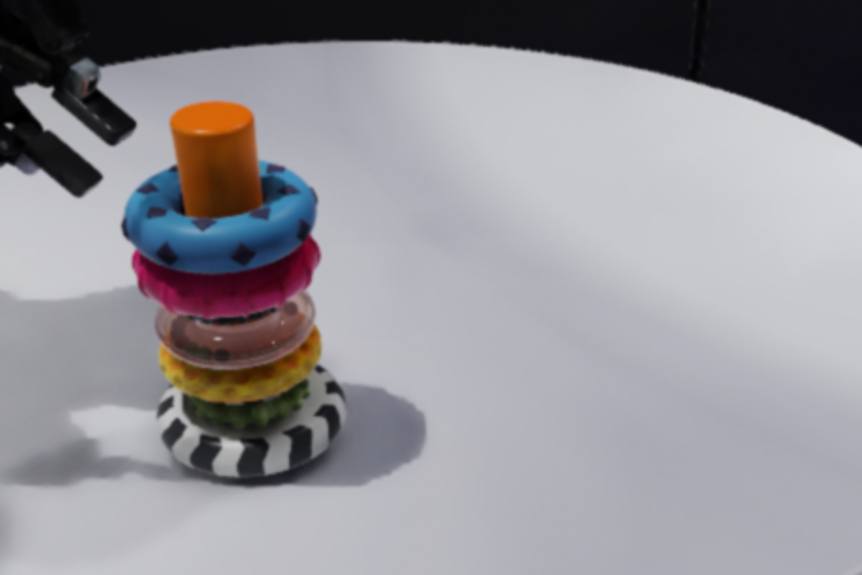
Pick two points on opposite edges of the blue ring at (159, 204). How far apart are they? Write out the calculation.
Real span ≈ 9.6 cm
Edge pixels: (121, 222), (317, 214)
Span in pixels = sqrt((317 - 121)^2 + (222 - 214)^2) = 196 px
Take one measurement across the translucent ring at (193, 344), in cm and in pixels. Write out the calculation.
Real span ≈ 7.9 cm
Edge pixels: (160, 342), (313, 324)
Span in pixels = sqrt((313 - 160)^2 + (342 - 324)^2) = 154 px
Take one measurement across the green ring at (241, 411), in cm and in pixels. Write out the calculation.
Real span ≈ 5.9 cm
Edge pixels: (197, 416), (305, 398)
Span in pixels = sqrt((305 - 197)^2 + (416 - 398)^2) = 109 px
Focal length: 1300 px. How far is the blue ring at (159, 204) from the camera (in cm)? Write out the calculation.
Depth = focal length * real span / span in pixels = 1300 * 9.6 / 196 = 63.7 cm
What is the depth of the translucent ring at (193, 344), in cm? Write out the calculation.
Depth = focal length * real span / span in pixels = 1300 * 7.9 / 154 = 66.7 cm
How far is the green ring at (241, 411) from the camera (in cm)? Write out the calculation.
Depth = focal length * real span / span in pixels = 1300 * 5.9 / 109 = 70.4 cm
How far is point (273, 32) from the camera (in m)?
2.090
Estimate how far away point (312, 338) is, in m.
0.724
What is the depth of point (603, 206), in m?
1.042
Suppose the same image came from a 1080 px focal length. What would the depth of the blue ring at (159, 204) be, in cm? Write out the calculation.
Depth = focal length * real span / span in pixels = 1080 * 9.6 / 196 = 52.9 cm
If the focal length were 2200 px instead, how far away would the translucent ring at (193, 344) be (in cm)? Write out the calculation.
Depth = focal length * real span / span in pixels = 2200 * 7.9 / 154 = 112.9 cm
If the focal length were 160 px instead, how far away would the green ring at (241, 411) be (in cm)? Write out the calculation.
Depth = focal length * real span / span in pixels = 160 * 5.9 / 109 = 8.7 cm
